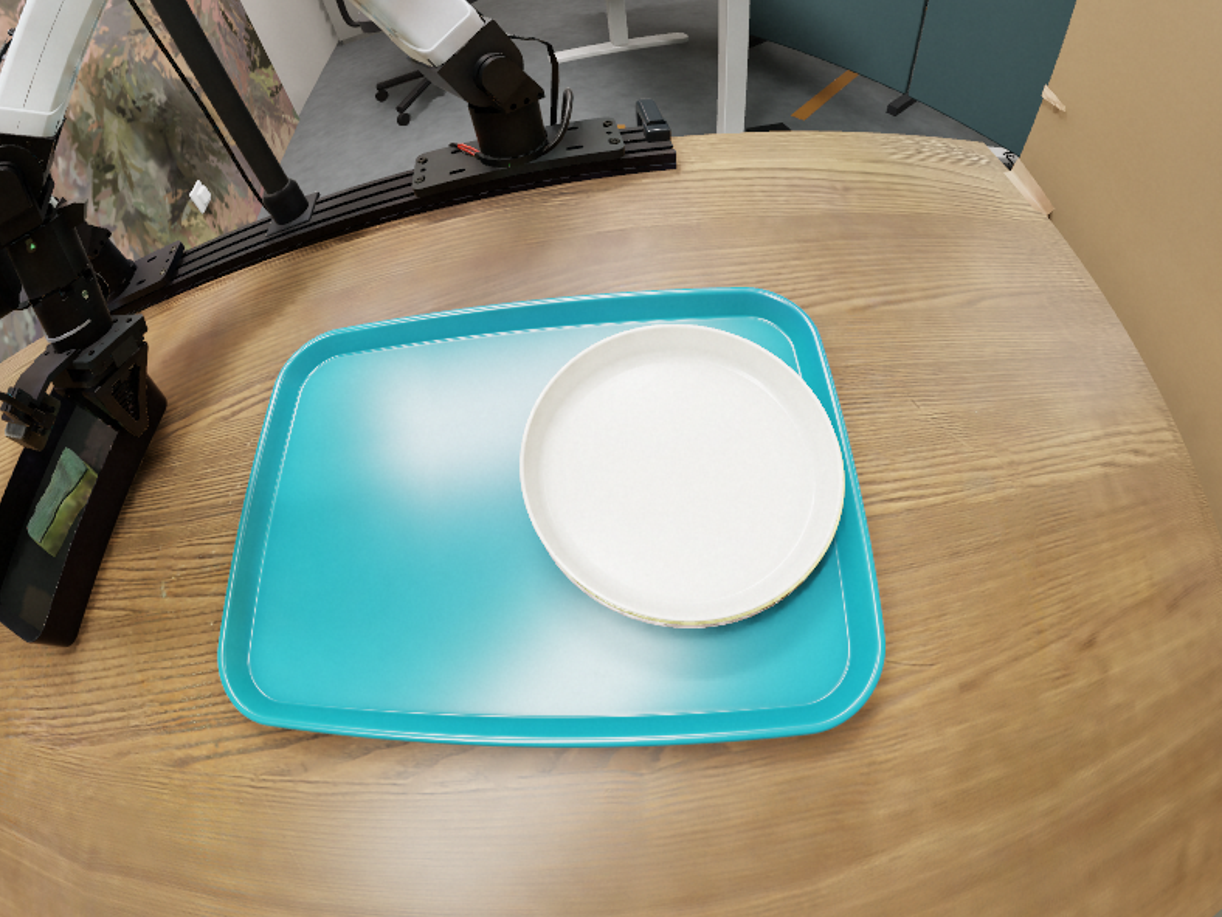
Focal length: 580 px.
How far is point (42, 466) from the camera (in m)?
0.453
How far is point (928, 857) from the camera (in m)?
0.240
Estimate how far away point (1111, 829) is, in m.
0.211
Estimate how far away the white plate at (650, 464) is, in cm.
33.4
